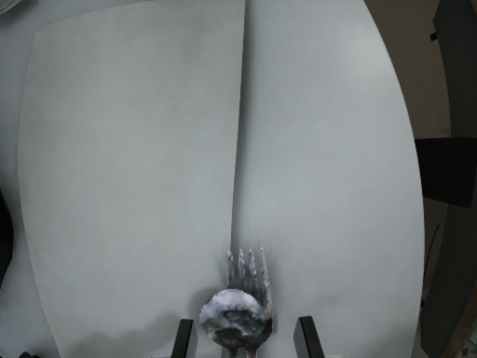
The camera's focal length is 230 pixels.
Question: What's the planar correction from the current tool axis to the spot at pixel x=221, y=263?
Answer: Left 1.3 centimeters, up 3.2 centimeters.

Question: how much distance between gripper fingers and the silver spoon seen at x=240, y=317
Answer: 0.8 centimeters.

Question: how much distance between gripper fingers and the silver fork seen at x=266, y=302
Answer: 1.7 centimeters.

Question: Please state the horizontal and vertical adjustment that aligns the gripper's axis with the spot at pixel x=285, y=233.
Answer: Right 2.1 centimeters, up 4.6 centimeters.

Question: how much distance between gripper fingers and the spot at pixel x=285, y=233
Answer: 5.5 centimeters.

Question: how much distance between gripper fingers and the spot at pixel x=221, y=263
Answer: 3.8 centimeters.

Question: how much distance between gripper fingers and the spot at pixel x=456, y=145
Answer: 36.3 centimeters.

